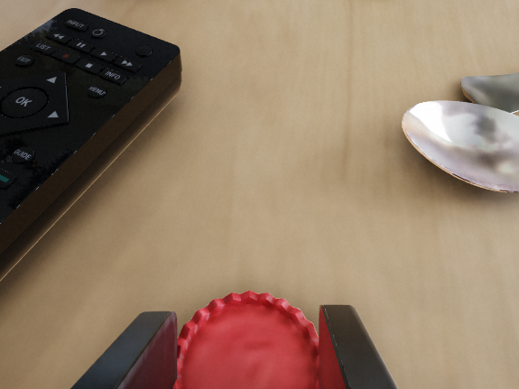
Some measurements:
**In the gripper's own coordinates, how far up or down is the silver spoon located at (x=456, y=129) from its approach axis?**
5.4 centimetres up.

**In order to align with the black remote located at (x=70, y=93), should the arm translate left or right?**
Left.

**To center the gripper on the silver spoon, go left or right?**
Right.

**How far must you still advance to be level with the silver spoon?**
8.5 centimetres.

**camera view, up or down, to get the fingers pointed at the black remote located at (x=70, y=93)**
Up.

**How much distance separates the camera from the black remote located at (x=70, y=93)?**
12.0 centimetres.

